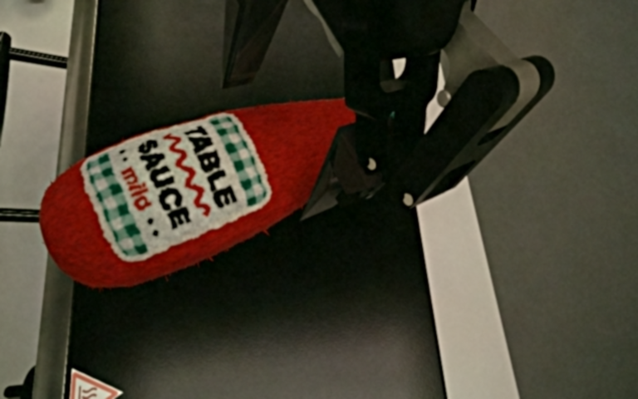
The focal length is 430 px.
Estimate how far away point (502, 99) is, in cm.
10.7
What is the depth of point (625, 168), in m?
0.593
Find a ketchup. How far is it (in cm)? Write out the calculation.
Pixel: (250, 183)
Edges: (182, 123), (220, 251)
Size in pixels = √((220 − 182)² + (251 − 123)²) = 134 px
Actual size ≈ 7.1 cm
Depth = focal length × actual size / size in pixels = 430 × 7.1 / 134 = 22.8 cm
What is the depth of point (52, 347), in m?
0.243
